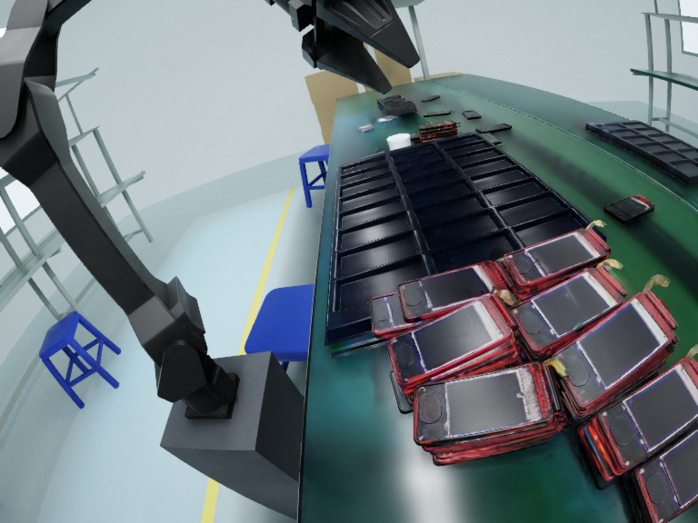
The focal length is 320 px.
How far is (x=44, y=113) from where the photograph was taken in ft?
0.486

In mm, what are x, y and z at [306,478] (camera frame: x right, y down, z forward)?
(-39, 202, 252)

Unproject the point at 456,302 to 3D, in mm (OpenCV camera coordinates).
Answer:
(101, 39, 291)

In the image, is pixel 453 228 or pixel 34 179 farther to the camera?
pixel 453 228

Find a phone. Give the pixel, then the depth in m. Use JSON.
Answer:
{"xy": [483, 275], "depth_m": 0.308}

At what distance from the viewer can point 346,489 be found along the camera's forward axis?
237 millimetres

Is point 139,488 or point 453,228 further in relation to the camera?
point 139,488

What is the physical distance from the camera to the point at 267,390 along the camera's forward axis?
0.361 m

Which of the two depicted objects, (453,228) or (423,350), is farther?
(453,228)

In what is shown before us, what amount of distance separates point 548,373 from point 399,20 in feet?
0.901

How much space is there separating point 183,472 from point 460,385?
4.184ft

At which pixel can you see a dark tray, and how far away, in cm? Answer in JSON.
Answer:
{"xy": [683, 154], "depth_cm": 48.0}

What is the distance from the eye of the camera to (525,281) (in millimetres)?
280

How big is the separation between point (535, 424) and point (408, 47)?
27.6 cm

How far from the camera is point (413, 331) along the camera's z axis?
0.287m

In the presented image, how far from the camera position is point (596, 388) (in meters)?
0.181

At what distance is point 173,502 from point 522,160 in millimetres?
1594

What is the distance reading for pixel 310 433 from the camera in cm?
29.3

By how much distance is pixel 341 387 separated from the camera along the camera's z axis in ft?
1.087
